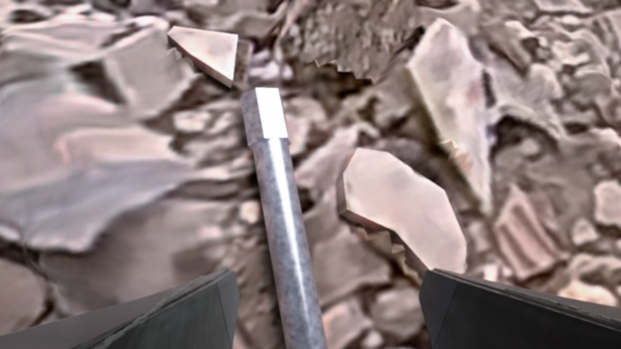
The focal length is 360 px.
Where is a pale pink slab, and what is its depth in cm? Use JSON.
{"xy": [419, 206], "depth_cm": 15.4}
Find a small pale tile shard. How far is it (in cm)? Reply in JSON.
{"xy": [212, 59], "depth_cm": 15.4}
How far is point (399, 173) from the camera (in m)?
0.16
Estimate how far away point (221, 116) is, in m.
0.16
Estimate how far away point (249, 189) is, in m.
0.15
